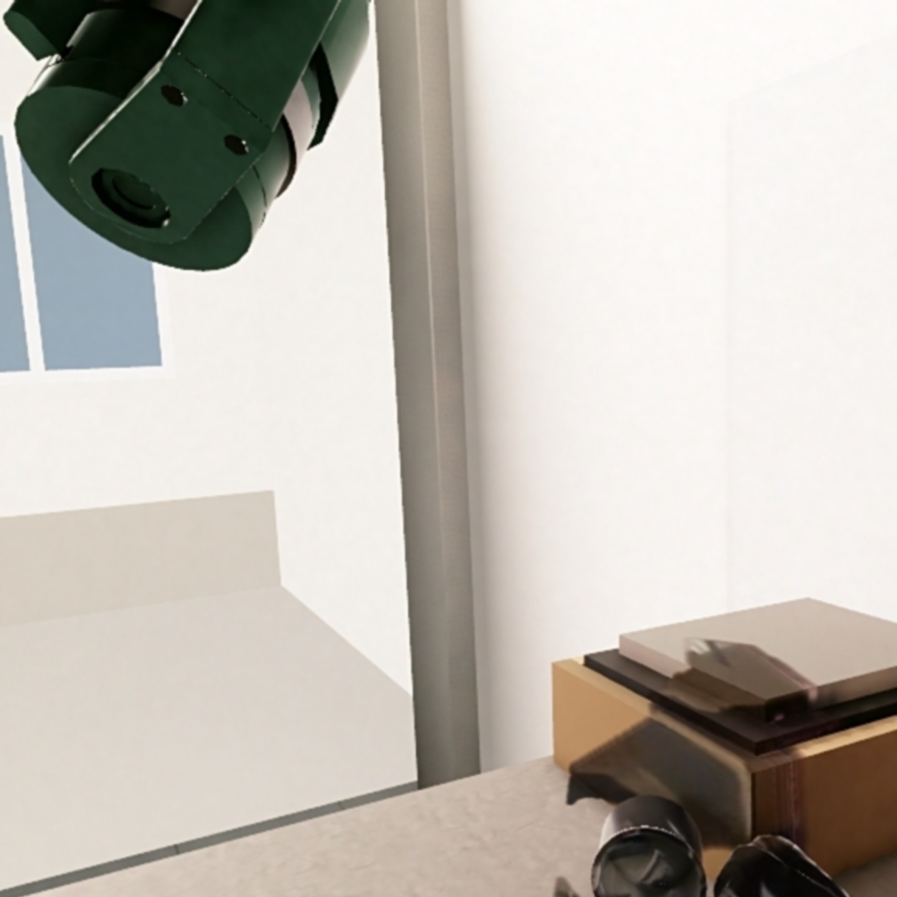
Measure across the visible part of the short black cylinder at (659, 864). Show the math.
Physical span ≈ 6.5 cm
Edge pixels: (591, 873), (702, 859)
Apparent span = sqrt((702 - 591)^2 + (873 - 859)^2) = 112 px
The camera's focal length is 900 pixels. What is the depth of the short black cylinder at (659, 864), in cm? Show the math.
Depth = focal length * physical span / apparent span = 900 * 6.5 / 112 = 52.2 cm
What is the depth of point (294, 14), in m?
0.21
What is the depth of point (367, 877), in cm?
59.2
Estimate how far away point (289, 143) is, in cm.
24.2
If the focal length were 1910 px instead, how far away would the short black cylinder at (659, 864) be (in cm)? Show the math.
Depth = focal length * physical span / apparent span = 1910 * 6.5 / 112 = 110.8 cm
